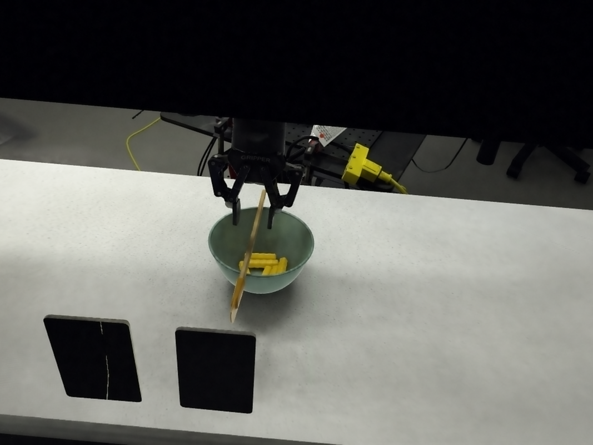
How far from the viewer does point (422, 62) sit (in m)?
0.30

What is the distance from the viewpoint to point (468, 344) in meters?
0.84

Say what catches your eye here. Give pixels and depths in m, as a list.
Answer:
- wooden spoon (246,262): 0.794 m

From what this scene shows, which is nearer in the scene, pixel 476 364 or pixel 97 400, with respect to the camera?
pixel 97 400

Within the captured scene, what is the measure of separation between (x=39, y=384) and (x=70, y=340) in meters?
0.32

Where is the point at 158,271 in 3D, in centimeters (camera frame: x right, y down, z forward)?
(-23.1, 8.1, 91.2)

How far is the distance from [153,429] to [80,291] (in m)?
0.35

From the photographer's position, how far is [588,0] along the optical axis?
0.28 metres

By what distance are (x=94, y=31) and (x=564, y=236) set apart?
1001 mm

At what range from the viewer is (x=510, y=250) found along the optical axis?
1022mm

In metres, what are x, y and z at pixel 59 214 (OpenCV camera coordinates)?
(-0.438, -0.014, 1.003)

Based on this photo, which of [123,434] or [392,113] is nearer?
[392,113]

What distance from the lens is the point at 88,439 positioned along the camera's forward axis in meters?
0.57

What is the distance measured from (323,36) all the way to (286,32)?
0.02 m

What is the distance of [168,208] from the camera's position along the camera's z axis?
104.1cm

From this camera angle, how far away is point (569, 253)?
3.370 feet

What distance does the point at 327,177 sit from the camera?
8.402ft

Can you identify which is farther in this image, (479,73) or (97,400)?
(97,400)
